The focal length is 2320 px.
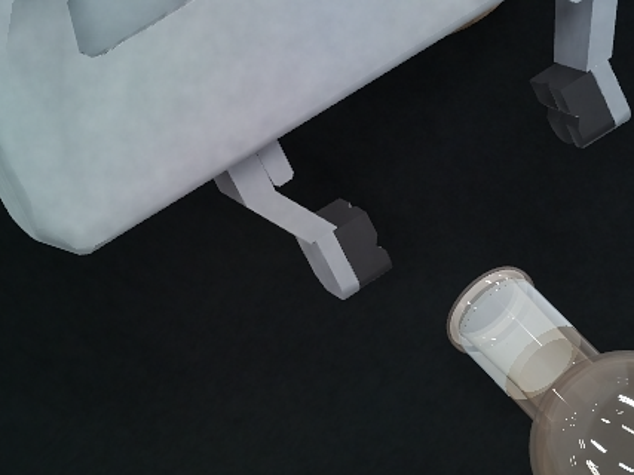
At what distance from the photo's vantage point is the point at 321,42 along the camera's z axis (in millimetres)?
531

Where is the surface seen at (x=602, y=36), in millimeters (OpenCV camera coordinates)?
(69, -49, 565)

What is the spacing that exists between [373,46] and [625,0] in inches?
6.11

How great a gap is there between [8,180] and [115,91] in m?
0.031

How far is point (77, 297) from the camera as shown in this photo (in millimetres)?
635

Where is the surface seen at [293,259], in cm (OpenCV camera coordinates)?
(-0.7, 0.6, 63.6)

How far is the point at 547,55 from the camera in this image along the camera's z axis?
661mm

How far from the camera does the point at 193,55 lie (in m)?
0.521

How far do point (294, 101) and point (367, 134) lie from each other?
123mm

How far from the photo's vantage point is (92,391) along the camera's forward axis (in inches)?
24.44

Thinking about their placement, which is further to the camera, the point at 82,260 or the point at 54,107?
the point at 82,260

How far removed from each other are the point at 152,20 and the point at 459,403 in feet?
0.494

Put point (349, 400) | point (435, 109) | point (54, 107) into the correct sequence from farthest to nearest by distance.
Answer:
point (435, 109) → point (349, 400) → point (54, 107)

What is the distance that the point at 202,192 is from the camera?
0.648m

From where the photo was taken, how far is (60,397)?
62.1cm

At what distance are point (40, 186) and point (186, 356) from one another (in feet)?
0.401

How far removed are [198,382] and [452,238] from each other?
8.0 cm

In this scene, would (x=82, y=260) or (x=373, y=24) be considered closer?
(x=373, y=24)

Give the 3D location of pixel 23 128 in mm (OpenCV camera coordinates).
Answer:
(-64, -24, 507)

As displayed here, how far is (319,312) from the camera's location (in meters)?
0.627

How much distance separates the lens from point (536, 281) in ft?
2.058

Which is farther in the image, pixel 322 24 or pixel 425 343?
pixel 425 343

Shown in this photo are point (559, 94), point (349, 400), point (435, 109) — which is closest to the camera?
point (559, 94)
